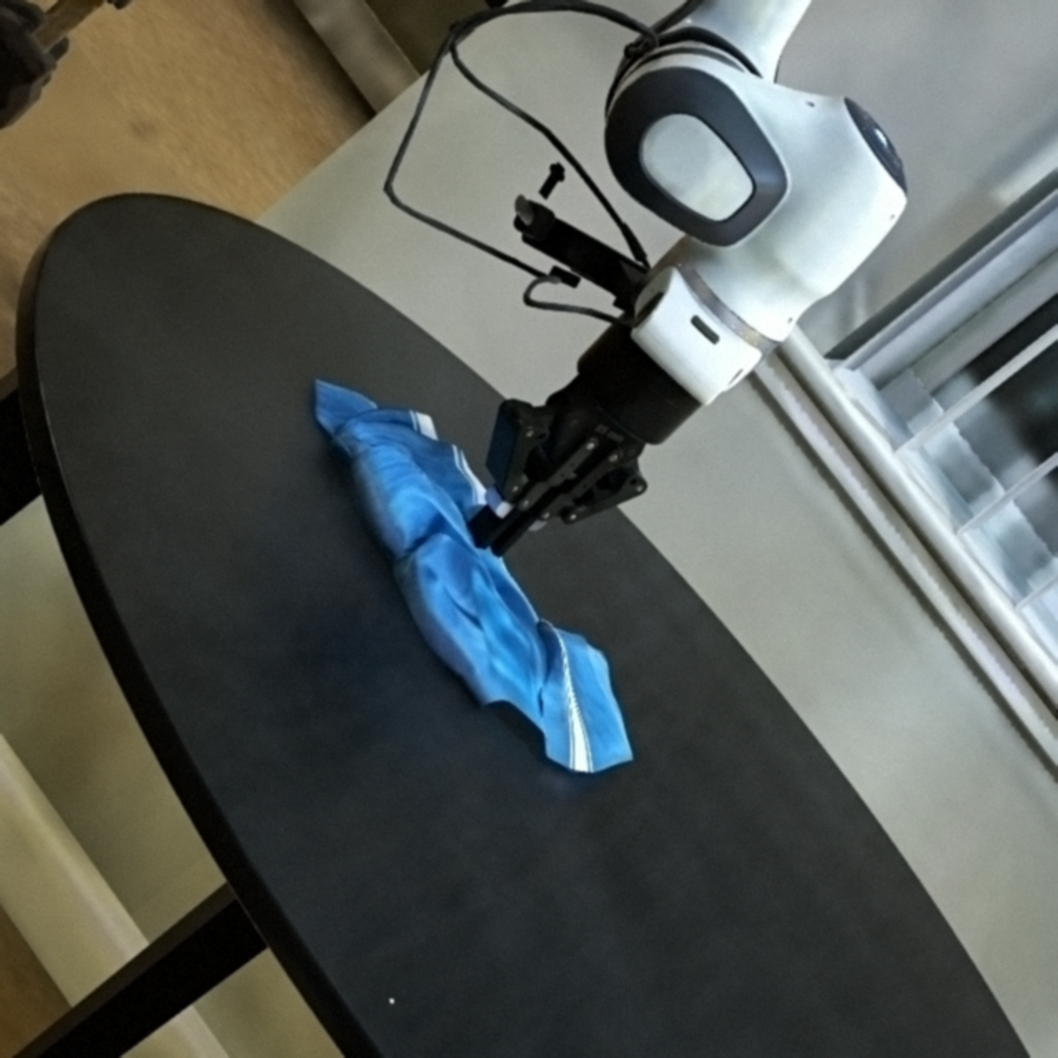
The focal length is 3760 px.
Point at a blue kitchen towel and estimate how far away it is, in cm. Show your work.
Location: (453, 609)
Edge pixels: (330, 384), (600, 769)
Span in pixels = sqrt((600 - 330)^2 + (769 - 384)^2) = 470 px
Actual span: about 30.6 cm
Distance from the camera = focal length * actual span / span in pixels = 3760 * 30.6 / 470 = 244.8 cm
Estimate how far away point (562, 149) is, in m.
2.297
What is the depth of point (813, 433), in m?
3.089
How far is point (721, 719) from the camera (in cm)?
264.9
